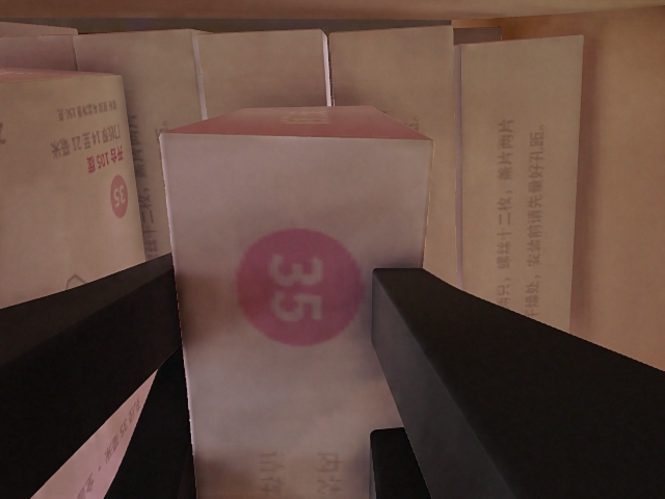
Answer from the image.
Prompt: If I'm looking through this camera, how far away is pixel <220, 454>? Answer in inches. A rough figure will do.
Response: About 3 inches.

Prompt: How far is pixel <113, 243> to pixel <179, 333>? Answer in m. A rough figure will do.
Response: 0.06 metres or so.

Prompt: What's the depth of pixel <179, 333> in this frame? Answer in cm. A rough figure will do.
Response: Approximately 7 centimetres.

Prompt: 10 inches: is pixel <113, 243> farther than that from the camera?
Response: Nope

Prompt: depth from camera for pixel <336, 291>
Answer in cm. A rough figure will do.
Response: 6 centimetres, roughly.

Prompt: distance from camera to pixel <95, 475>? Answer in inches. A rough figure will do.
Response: 4 inches or so.

